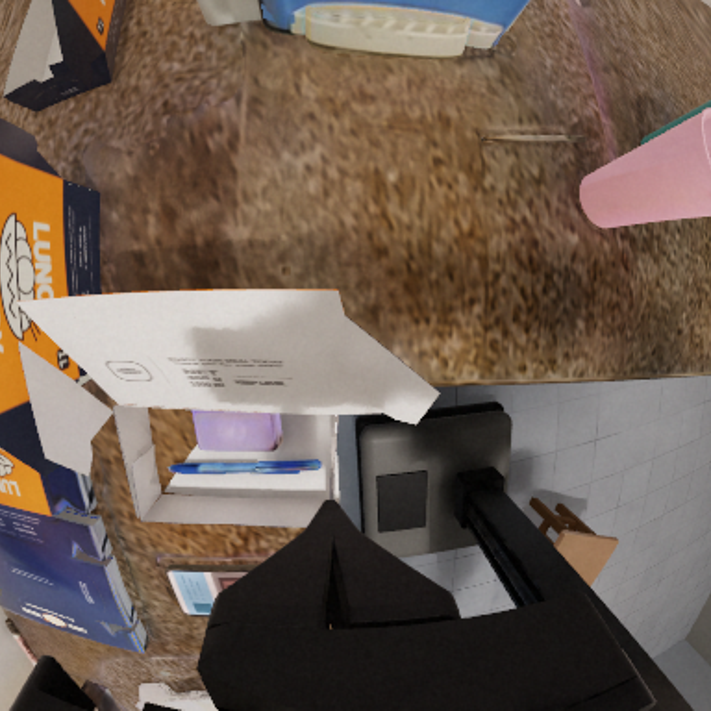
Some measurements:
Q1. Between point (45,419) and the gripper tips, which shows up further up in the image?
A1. In the image, point (45,419) appears further up.

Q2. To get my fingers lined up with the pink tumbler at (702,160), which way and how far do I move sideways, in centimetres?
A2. About 25.2cm right.

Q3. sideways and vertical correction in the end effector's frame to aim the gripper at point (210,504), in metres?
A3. Move the gripper 0.111m left and 0.130m down.

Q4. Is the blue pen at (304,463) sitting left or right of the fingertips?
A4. It's left for the blue pen at (304,463).

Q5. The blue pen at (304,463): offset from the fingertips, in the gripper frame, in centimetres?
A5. You'd move 2.1cm left, 8.8cm down and 18.4cm forward.

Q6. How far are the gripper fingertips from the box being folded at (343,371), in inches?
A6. 3.8in away.

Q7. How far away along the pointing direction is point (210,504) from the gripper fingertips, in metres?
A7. 0.171m from the fingertips.

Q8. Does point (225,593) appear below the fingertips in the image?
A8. Yes.

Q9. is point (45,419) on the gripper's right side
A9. No.

